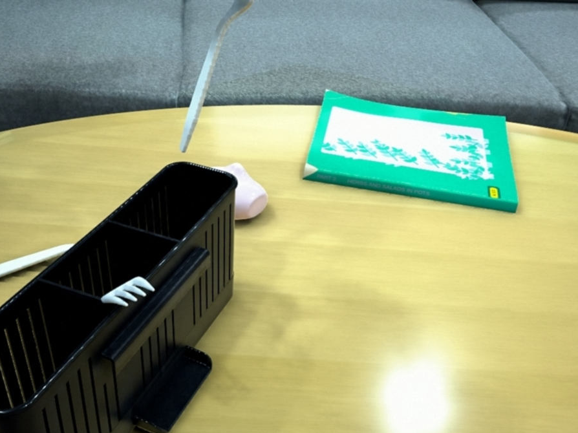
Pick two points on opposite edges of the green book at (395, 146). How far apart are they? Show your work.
True span ≈ 22.9 cm
Endpoints: (314, 133), (511, 165)
Apparent span = √((511 - 314)² + (165 - 133)²) = 200 px
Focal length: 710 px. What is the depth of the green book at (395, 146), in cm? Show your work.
Distance = focal length · true span / apparent span = 710 · 22.9 / 200 = 81.3 cm
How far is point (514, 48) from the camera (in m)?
1.457
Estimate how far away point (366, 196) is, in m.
0.747
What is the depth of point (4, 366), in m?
0.419
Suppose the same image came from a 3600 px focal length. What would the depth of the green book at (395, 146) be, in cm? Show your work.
Distance = focal length · true span / apparent span = 3600 · 22.9 / 200 = 412.2 cm
